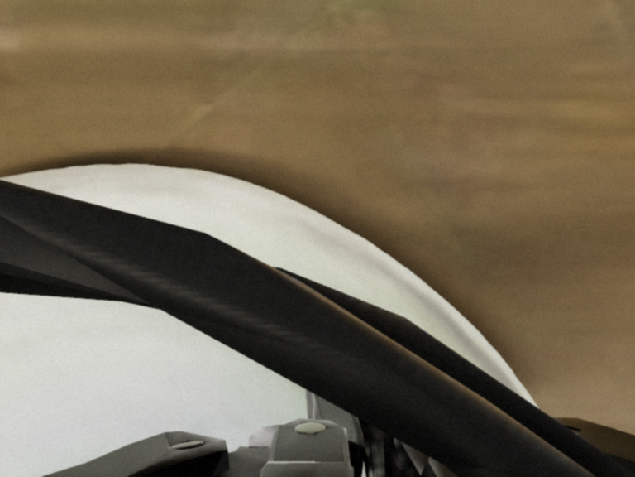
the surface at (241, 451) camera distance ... 13.0 cm
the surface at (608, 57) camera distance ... 19.0 cm
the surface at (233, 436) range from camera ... 17.9 cm
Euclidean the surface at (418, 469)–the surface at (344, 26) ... 11.2 cm
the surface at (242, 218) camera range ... 16.0 cm
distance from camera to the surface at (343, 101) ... 18.5 cm
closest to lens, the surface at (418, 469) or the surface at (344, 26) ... The surface at (418, 469)
